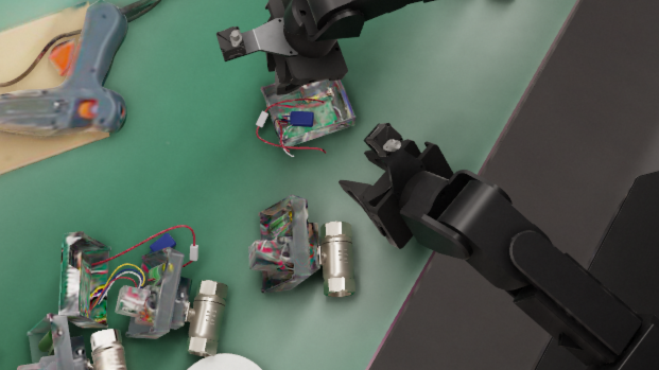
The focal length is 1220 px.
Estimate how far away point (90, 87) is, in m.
1.433
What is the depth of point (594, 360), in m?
1.202
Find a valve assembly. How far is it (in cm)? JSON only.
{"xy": [62, 358], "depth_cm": 127.7}
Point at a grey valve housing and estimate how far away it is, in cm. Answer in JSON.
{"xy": [284, 233], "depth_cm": 134.2}
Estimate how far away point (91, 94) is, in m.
1.424
